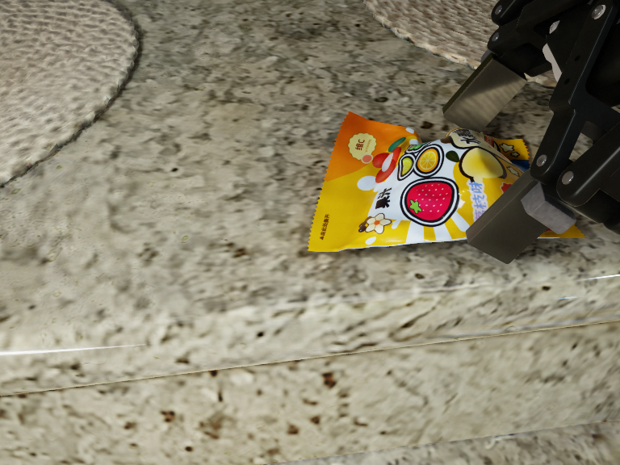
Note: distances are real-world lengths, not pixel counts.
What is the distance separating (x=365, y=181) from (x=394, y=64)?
14.2 centimetres

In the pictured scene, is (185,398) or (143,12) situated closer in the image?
(185,398)

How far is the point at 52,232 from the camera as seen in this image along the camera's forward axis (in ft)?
1.12

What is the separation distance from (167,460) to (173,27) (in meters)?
0.32

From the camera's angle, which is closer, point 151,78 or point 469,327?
point 469,327

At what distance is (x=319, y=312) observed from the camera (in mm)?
290

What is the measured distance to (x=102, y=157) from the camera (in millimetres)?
390

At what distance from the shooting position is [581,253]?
0.30 meters

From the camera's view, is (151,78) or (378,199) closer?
(378,199)

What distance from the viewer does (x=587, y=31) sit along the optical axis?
25.3cm

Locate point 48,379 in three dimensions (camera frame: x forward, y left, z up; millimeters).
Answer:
(293, 108, -61)

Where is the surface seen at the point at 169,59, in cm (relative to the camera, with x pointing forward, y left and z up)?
(48.1, 9.5, 11.7)

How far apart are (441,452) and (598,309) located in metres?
0.12

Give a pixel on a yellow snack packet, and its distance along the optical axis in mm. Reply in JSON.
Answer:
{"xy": [370, 161], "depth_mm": 343}

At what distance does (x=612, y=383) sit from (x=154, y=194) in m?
0.24

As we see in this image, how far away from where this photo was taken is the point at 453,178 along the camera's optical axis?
0.996 feet

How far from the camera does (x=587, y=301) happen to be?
29.2 centimetres

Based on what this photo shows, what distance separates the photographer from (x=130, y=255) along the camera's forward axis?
0.32 meters
